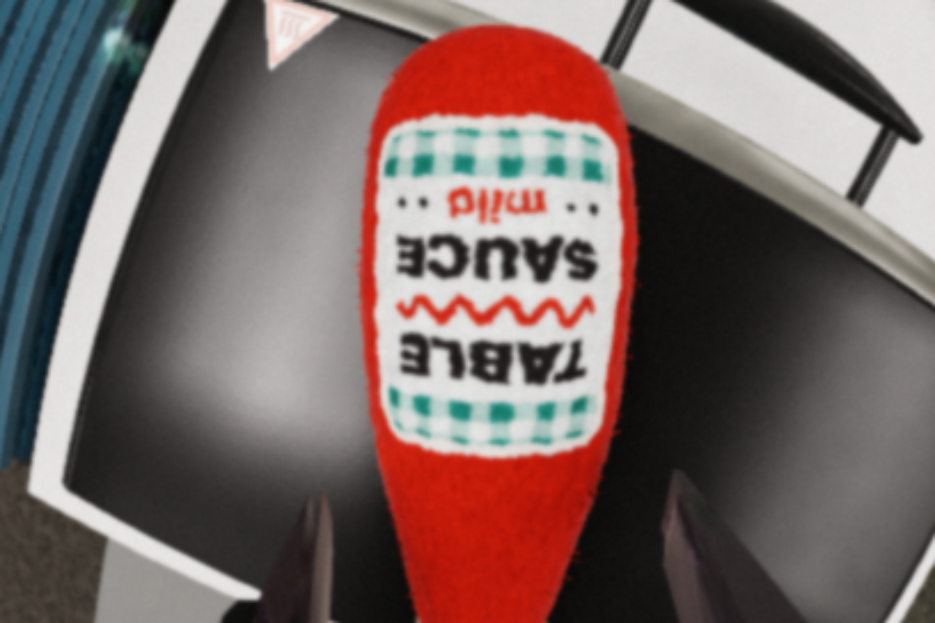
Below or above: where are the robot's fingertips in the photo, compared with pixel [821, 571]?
Above
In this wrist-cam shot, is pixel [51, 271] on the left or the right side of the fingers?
Left
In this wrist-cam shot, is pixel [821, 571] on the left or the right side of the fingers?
Right
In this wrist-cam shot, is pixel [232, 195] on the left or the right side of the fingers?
Left
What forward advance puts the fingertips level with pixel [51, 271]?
Roughly 249 mm
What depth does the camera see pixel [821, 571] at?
Roughly 228 mm
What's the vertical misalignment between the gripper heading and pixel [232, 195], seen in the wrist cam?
68 mm up
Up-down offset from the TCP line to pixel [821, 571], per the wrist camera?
74 mm down
